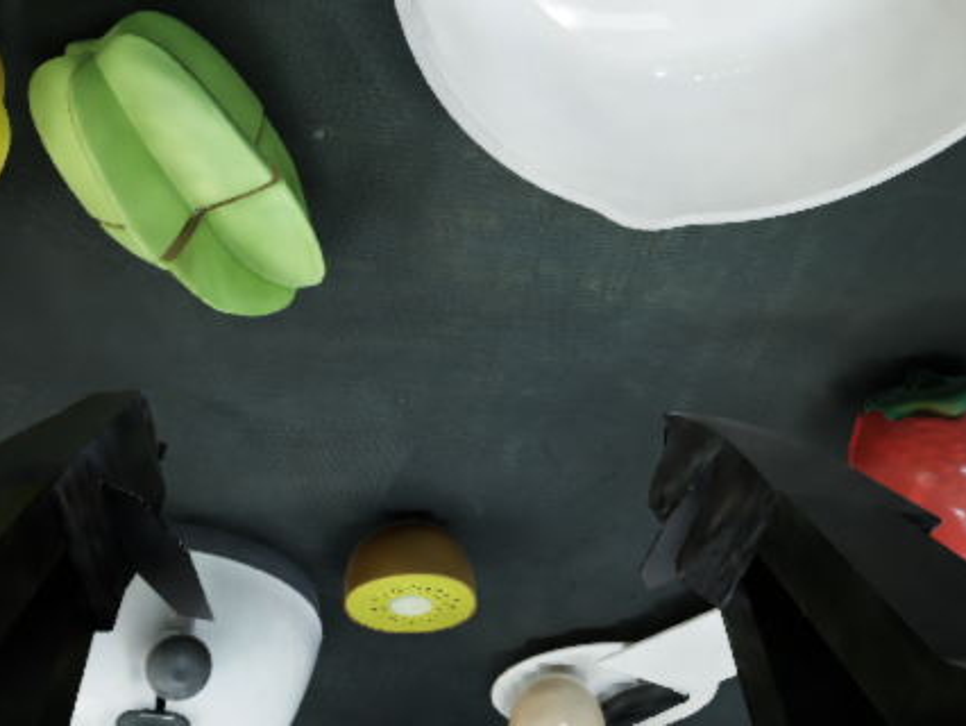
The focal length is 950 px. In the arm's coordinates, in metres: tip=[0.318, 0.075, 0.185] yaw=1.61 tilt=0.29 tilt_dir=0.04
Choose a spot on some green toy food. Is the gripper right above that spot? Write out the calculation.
Green toy food: pixel (171, 148)
Spot straight below the gripper: (400, 56)
Offset right in the image ≈ -0.042 m
Offset up in the image ≈ 0.000 m
Image right, in the arm's axes = (cos(yaw), sin(yaw)) = (cos(1.61), sin(1.61)) = (-0.039, 0.999)
Image up, in the arm's axes = (-sin(yaw), cos(yaw)) = (-0.999, -0.039)
Move = offset right * image right + offset up * image up = -0.042 * (-0.039, 0.999) + 0.000 * (-0.999, -0.039) = (0.002, -0.042) m
New position = tip + move = (0.318, 0.075) + (0.002, -0.042) = (0.320, 0.033) m
Length of the move = sqrt(0.002^2 + (-0.042)^2) = 0.042 m
Lined up (within 0.02 m)? 0.042 >= 0.02, so no
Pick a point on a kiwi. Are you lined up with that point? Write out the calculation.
Kiwi: pixel (431, 591)
Spot straight below the gripper: (400, 56)
Offset right in the image ≈ 0.011 m
Offset up in the image ≈ -0.182 m
Image right, in the arm's axes = (cos(yaw), sin(yaw)) = (cos(1.61), sin(1.61)) = (-0.039, 0.999)
Image up, in the arm's axes = (-sin(yaw), cos(yaw)) = (-0.999, -0.039)
Move = offset right * image right + offset up * image up = 0.011 * (-0.039, 0.999) + (-0.182) * (-0.999, -0.039) = (0.181, 0.018) m
New position = tip + move = (0.318, 0.075) + (0.181, 0.018) = (0.499, 0.093) m
Length of the move = sqrt(0.181^2 + 0.018^2) = 0.182 m
Lined up (within 0.02 m)? 0.182 >= 0.02, so no
